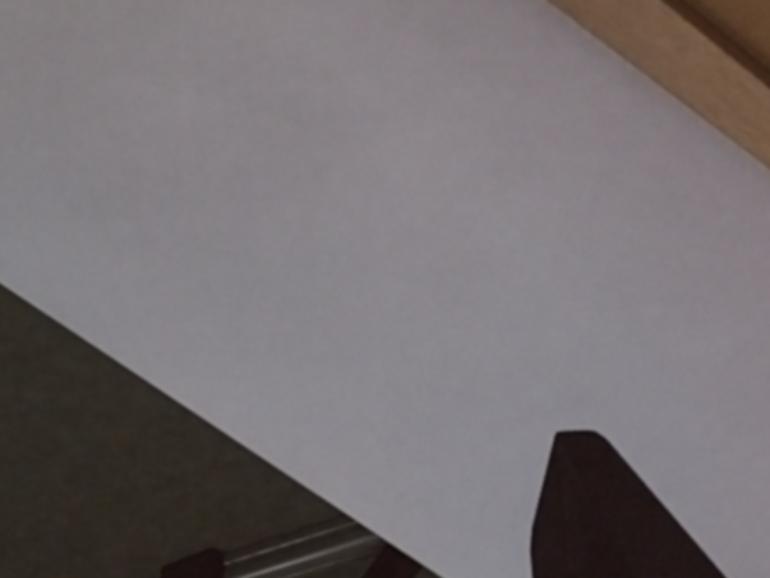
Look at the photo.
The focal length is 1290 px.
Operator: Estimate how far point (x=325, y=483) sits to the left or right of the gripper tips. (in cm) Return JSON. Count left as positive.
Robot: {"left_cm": -2.6}
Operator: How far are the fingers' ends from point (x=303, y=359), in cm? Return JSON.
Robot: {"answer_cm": 16.8}
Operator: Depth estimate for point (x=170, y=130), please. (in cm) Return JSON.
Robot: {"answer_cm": 21.3}
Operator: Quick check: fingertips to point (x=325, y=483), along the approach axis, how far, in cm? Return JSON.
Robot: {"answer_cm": 12.9}
